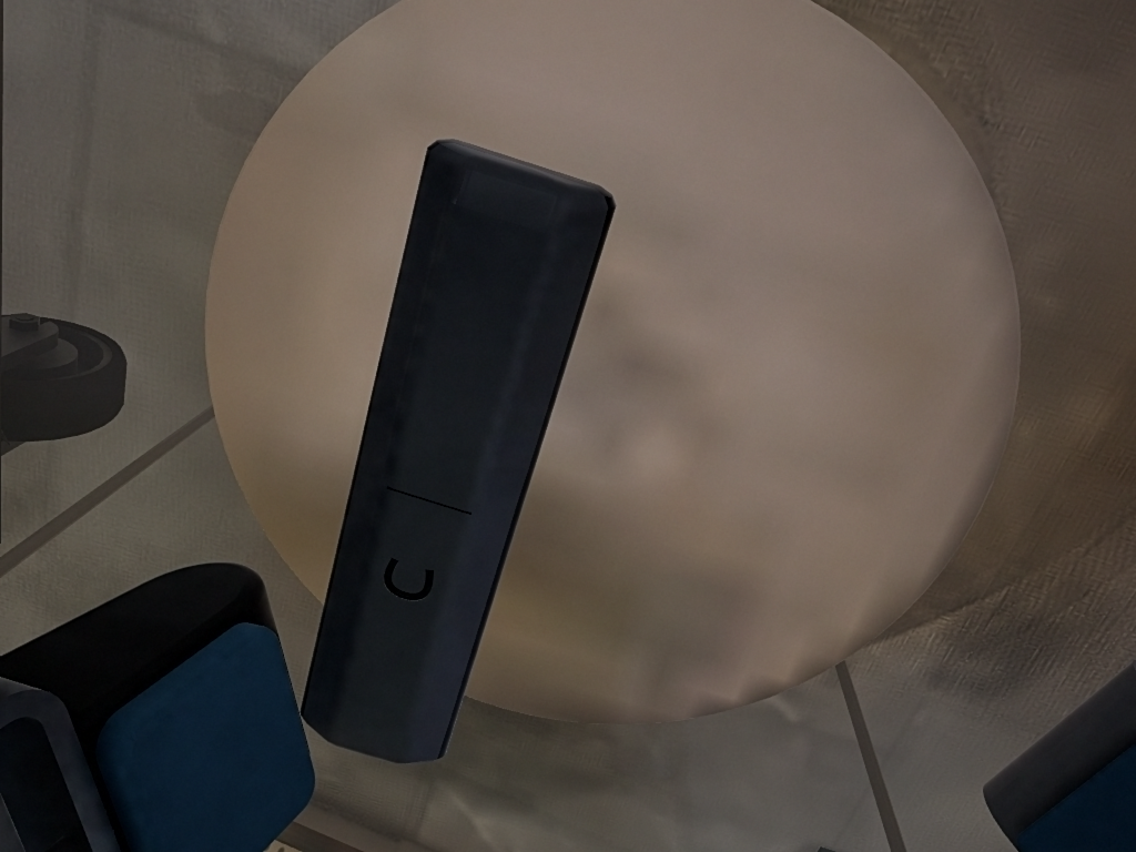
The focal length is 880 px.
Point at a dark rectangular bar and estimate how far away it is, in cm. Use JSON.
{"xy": [470, 369], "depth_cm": 20.3}
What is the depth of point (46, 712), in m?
0.07
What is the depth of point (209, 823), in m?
0.08
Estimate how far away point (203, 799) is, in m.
0.08
